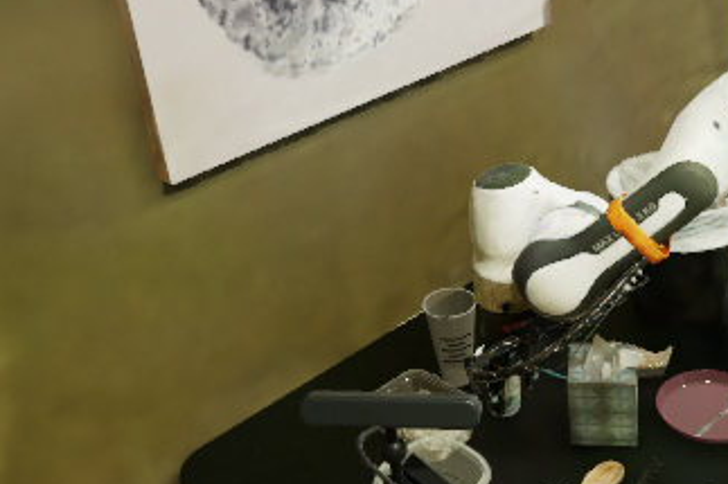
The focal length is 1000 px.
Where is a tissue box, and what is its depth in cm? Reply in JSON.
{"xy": [596, 404], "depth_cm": 165.7}
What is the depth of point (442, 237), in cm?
210.9
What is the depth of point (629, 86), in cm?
242.9
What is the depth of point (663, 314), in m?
1.967
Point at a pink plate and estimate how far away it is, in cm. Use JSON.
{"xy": [704, 401], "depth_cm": 176.3}
